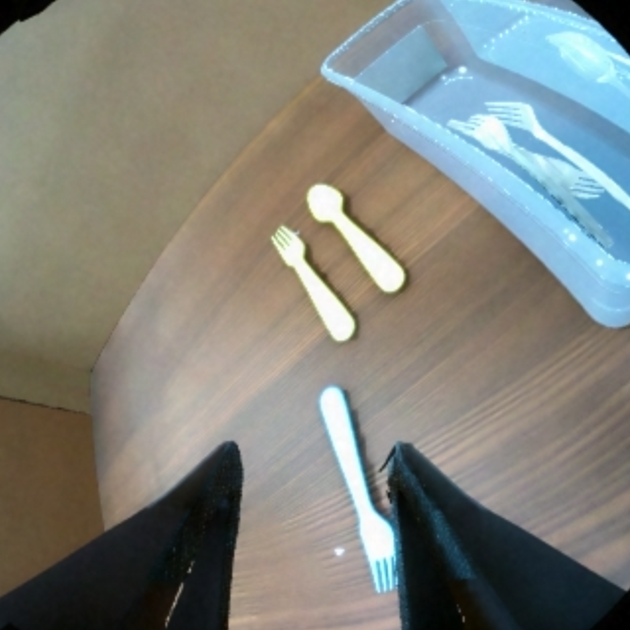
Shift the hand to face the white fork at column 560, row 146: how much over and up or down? 164 millimetres to the right; 113 millimetres up
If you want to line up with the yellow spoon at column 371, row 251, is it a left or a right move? right
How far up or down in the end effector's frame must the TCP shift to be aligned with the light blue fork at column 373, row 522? 138 millimetres down
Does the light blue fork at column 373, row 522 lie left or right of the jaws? right
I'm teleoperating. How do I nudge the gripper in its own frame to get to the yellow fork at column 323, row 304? 6 millimetres to the right; 34 millimetres down; 218 millimetres forward
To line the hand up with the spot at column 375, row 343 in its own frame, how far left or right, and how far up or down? 45 millimetres to the right; 50 millimetres down
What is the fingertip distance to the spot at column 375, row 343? approx. 187 millimetres
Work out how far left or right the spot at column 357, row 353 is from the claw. 32 millimetres to the right
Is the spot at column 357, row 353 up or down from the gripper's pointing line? down
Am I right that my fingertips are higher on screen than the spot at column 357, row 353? no
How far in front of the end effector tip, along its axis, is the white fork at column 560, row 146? approx. 154 millimetres
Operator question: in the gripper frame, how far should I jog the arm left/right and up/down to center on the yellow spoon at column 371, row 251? 44 millimetres to the right; 12 millimetres up
